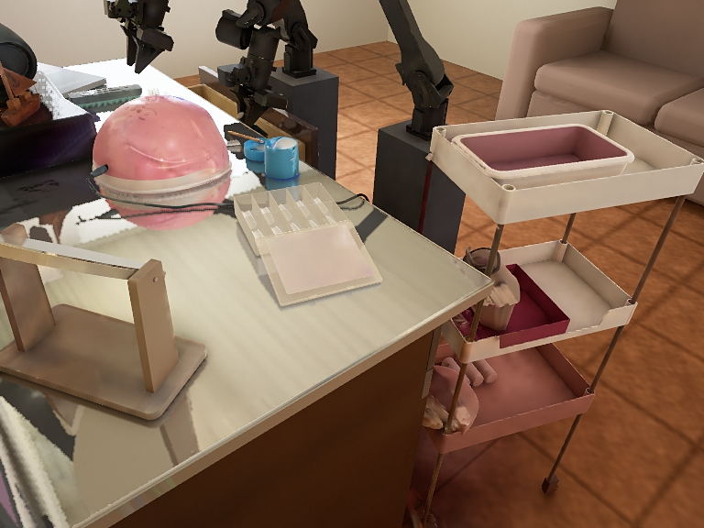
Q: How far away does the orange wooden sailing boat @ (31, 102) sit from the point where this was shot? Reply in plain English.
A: Depth: 0.858 metres.
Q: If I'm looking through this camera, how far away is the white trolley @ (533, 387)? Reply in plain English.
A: Looks like 1.208 metres.
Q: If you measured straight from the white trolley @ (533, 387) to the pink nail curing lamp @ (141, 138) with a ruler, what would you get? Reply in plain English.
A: About 0.948 metres apart.
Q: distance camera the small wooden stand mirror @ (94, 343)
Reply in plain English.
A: That's 0.563 metres.
